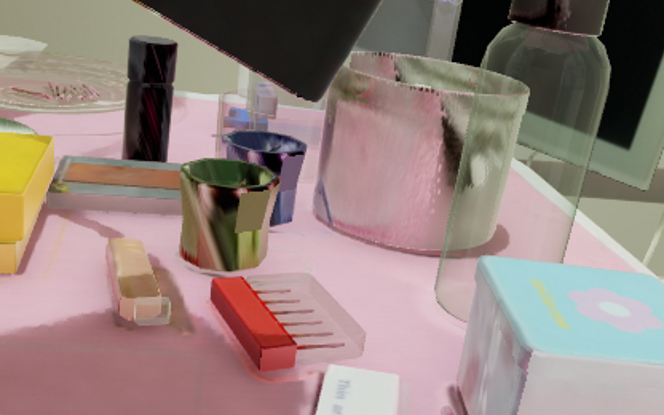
* **front-most of point <198, 34>, the clear pump spray bottle located at <532, 117>:** point <198, 34>
* **front-most of point <425, 163>, the red bur stand located at <281, 310>:** red bur stand located at <281, 310>
* **front-most of the white articulating paper booklet located at <353, 396>, point <374, 168>:** white articulating paper booklet located at <353, 396>
* **front-most of point <586, 284>, point <216, 179>:** point <586, 284>
* **the white articulating paper booklet located at <353, 396> → the clear pump spray bottle located at <532, 117> length (centimeters):** 8.6
